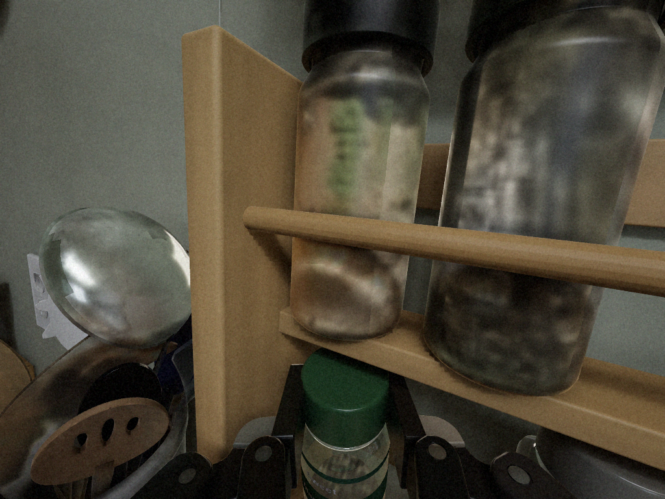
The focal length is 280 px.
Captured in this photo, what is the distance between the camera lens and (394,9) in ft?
0.235

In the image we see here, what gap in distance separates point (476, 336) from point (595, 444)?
39 mm

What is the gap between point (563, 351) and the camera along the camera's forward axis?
0.067m

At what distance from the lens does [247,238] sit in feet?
0.293

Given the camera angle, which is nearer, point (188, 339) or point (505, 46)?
point (505, 46)

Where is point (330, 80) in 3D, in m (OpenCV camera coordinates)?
(0.000, -0.047, 0.077)

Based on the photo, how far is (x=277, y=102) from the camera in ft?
0.302

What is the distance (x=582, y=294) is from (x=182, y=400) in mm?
287

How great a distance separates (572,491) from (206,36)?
163 millimetres

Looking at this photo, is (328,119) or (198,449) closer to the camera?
(328,119)

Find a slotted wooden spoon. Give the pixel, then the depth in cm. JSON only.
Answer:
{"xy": [53, 464], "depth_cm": 13.7}

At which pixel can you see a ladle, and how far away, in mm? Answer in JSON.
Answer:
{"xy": [85, 249], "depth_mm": 141}

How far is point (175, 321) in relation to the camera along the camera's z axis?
0.572 ft

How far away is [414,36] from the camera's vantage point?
0.075 meters

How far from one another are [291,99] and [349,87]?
0.032 metres

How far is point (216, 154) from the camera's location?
0.075m

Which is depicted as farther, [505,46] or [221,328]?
[221,328]

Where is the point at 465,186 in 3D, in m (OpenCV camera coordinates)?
(0.035, -0.017, 0.073)

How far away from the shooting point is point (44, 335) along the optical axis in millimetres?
232
